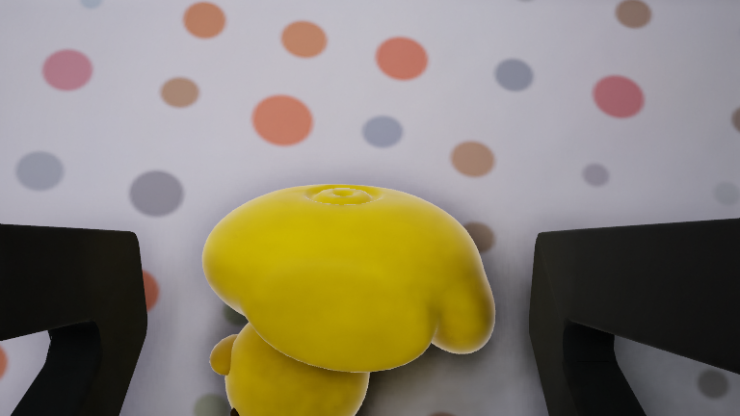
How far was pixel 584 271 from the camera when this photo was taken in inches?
2.59

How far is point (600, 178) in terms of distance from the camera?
0.106 m

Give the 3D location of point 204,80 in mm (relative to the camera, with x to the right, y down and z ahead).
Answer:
(-27, -21, 109)

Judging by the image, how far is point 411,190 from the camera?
105 mm

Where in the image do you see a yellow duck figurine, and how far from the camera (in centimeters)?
[419,283], 7.4 centimeters

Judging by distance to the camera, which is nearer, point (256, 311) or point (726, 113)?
point (256, 311)

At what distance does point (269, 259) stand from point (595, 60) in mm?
68

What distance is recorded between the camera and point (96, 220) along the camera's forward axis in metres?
0.104

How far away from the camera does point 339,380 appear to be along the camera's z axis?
0.083 metres

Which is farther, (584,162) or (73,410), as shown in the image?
(584,162)

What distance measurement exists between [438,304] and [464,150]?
0.122 feet

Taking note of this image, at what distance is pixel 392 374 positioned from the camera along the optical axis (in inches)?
3.95

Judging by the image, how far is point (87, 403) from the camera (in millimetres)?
70

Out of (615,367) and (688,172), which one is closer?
(615,367)

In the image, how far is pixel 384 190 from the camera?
8.9cm

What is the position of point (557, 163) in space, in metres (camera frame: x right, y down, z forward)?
(0.030, -0.007, 0.106)

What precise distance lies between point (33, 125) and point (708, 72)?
0.367ft

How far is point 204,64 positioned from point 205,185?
0.068 ft
